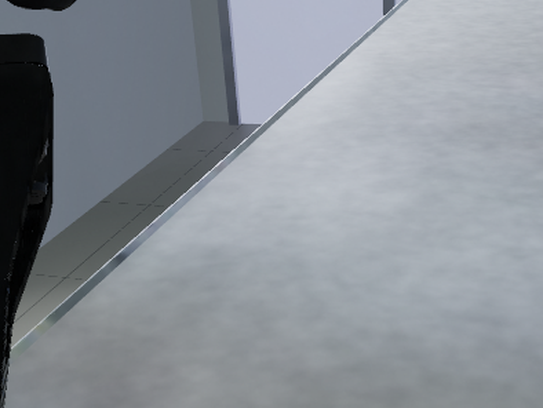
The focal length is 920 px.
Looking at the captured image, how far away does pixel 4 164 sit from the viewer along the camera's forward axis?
0.209 metres

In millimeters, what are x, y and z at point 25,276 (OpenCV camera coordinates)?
(-65, 19, 242)

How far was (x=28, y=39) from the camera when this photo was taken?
0.714 ft

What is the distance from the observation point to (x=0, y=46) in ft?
0.706

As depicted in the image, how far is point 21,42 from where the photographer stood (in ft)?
0.712

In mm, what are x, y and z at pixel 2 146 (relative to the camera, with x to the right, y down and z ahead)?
(-61, -13, 209)

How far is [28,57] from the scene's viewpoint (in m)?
0.215

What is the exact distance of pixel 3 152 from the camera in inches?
8.22

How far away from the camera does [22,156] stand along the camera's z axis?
0.689 ft

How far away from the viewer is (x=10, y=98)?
21.0 centimetres

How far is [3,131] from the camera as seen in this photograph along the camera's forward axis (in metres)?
0.209

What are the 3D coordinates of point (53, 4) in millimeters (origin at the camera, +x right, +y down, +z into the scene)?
(-66, -60, 283)
